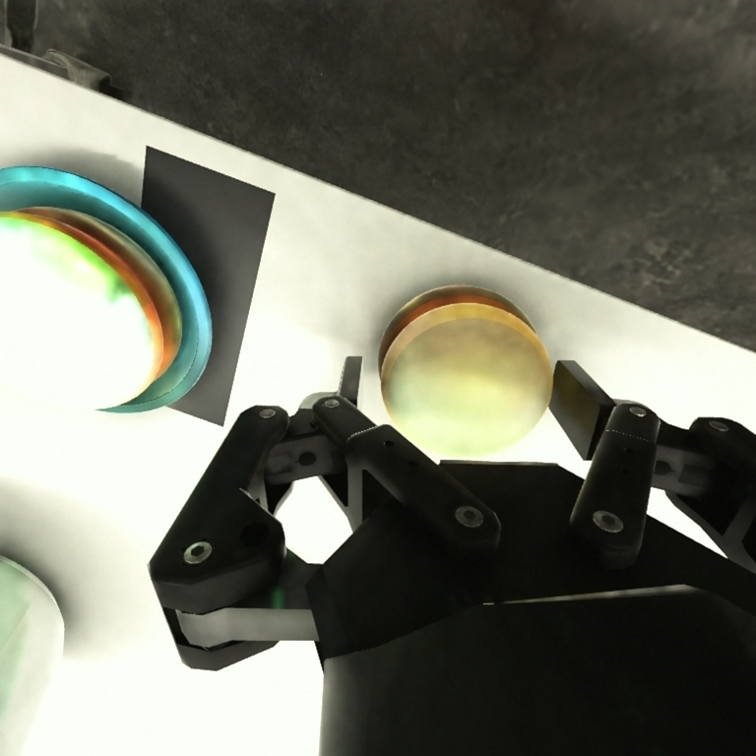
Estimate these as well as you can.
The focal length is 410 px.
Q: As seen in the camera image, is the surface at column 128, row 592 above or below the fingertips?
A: Below
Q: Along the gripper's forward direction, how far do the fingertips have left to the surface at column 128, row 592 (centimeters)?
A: 0.8cm
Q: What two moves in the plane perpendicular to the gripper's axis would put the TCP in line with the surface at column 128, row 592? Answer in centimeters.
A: Left 18.9cm, then down 15.9cm
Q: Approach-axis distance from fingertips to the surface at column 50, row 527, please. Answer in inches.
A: 0.3in
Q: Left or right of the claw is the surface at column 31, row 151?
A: Left
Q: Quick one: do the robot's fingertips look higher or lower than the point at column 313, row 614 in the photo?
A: Higher
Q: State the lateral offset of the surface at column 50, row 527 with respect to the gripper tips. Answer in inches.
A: Left 8.6in
